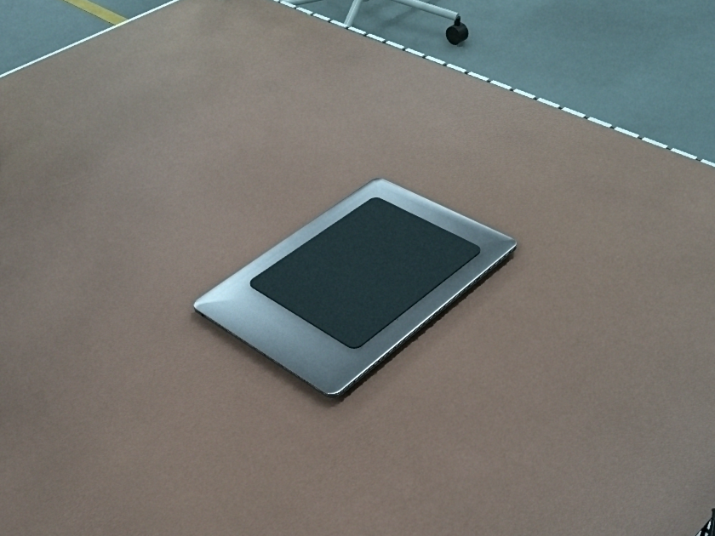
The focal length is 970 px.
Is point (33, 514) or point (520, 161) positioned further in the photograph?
point (520, 161)

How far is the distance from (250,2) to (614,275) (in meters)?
0.879

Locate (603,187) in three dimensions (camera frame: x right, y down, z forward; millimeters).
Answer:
(295, -97, 1178)

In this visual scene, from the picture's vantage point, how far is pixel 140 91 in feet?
4.708

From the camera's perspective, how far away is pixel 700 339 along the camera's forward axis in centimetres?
97.0

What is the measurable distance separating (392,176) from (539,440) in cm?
45.1

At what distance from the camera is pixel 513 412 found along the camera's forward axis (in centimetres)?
91.1

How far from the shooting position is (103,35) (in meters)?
1.589

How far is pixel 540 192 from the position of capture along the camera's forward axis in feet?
3.864

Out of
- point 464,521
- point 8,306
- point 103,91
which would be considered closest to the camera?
point 464,521

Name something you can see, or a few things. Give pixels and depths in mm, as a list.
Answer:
- silver laptop (340,364): 949 mm

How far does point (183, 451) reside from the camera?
896 millimetres

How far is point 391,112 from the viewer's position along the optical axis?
52.89 inches

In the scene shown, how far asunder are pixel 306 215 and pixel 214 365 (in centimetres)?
26.2

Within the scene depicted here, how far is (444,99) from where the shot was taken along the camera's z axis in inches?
53.65

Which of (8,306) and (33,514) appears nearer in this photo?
(33,514)

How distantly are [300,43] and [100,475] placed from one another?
85.0 centimetres

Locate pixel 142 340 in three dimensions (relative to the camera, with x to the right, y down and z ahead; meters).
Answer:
(-0.226, 0.077, 1.016)
